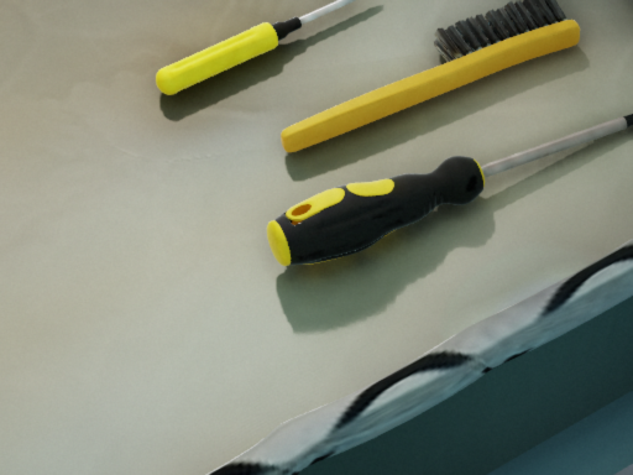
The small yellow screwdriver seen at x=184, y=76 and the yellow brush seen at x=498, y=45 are 163 mm apart.
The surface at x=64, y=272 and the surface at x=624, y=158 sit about 285 mm from each other.
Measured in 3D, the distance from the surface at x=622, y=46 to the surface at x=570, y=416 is 199 mm.
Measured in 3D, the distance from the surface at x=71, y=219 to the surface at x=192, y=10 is 150 mm.
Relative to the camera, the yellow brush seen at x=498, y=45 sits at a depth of 1013 mm.
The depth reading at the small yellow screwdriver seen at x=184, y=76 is 1013 mm.
